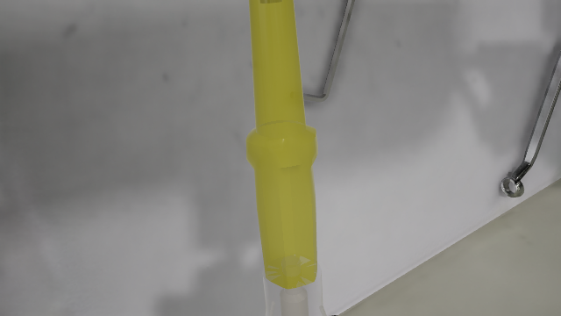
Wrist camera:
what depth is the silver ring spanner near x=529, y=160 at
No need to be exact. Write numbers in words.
forty-seven centimetres

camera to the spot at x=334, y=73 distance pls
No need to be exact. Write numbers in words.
thirty-three centimetres

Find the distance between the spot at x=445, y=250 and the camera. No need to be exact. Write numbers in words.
forty-eight centimetres

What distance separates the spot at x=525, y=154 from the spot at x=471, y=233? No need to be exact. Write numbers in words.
ten centimetres

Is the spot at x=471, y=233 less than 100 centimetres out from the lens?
yep

